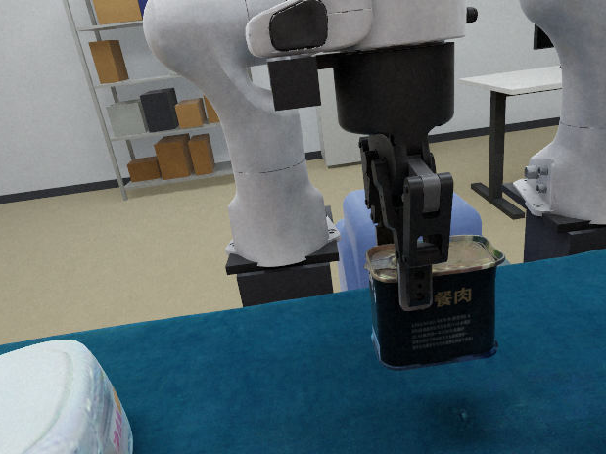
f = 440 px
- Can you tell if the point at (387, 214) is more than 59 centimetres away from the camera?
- nope
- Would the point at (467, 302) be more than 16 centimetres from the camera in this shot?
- yep
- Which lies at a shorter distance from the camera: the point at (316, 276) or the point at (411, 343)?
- the point at (411, 343)
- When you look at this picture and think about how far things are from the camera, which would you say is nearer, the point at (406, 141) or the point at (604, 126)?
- the point at (406, 141)
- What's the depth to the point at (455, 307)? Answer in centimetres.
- 31.7 centimetres
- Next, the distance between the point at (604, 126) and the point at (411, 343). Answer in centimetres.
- 49.2 centimetres
